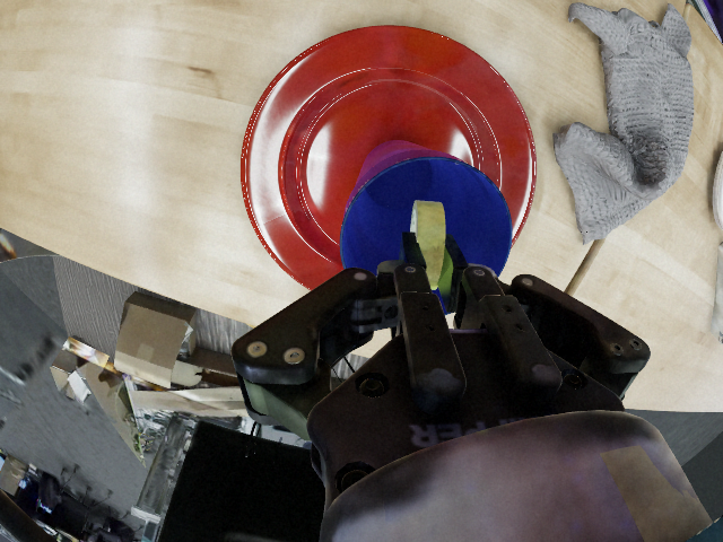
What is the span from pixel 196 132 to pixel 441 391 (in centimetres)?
30.8

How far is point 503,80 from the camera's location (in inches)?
9.20

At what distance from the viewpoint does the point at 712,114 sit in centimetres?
24.4

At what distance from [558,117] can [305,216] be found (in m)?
0.26

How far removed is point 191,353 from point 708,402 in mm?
2030

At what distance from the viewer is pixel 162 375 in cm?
132.9

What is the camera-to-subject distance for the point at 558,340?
11.7cm

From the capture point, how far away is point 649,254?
1.117 ft

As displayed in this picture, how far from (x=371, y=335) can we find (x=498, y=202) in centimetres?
9.6

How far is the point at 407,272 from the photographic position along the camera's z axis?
0.12 metres

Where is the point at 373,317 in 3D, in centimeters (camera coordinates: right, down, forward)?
(0.4, 1.7, 12.2)

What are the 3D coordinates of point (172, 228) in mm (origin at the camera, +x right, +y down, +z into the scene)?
(-196, -44, 320)

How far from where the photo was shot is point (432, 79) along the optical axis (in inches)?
9.75

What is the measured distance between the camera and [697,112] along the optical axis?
246 millimetres

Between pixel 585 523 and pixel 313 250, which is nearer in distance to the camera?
pixel 585 523

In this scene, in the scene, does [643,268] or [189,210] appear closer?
[189,210]

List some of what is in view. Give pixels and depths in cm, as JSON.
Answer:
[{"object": "grey cloth", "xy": [664, 95], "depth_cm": 22.5}, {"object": "cardboard box", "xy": [164, 330], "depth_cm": 134.3}]

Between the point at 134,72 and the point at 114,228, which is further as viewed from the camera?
the point at 114,228
